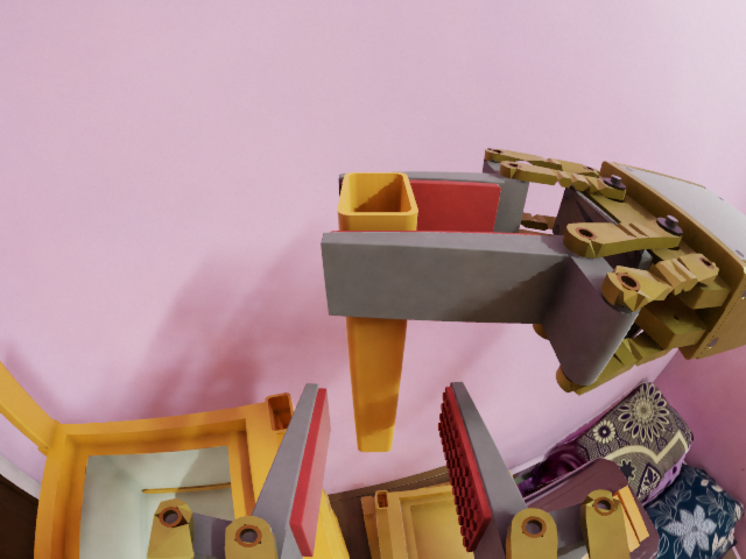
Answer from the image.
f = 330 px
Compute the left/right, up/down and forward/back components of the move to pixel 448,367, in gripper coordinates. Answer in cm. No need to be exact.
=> right by 9 centimetres, down by 15 centimetres and forward by 25 centimetres
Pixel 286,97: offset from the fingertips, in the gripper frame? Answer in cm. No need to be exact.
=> left by 6 centimetres, up by 13 centimetres and forward by 11 centimetres
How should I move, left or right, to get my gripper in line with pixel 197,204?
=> left
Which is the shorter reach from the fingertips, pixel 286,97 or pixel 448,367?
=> pixel 286,97
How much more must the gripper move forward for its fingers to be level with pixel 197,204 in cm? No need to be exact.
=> 12 centimetres
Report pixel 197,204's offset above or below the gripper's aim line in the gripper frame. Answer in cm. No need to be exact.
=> up by 7 centimetres
